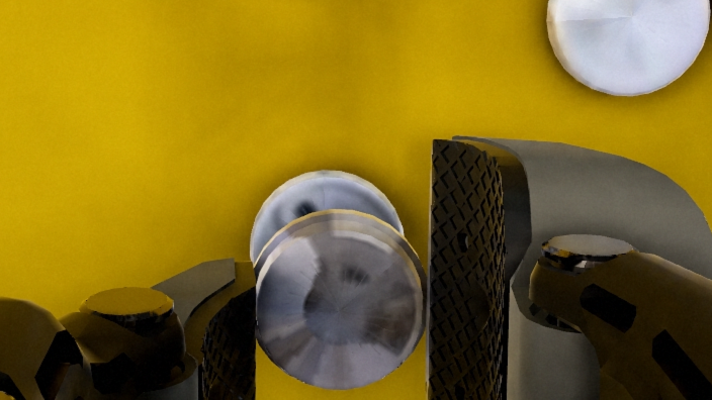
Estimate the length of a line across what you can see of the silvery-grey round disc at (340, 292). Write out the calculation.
Actual size ≈ 2.5 cm
Endpoints: (340, 209), (340, 389)
Size in pixels = 389 - 209 = 180 px
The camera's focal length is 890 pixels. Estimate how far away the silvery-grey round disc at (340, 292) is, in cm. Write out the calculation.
Distance from the camera = focal length · actual size / size in pixels = 890 · 2.5 / 180 = 12.4 cm
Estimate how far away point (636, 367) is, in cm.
6.1
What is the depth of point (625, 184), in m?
0.087
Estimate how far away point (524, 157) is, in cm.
9.1
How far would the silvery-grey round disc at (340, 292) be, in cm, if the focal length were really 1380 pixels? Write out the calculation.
Distance from the camera = focal length · actual size / size in pixels = 1380 · 2.5 / 180 = 19.2 cm
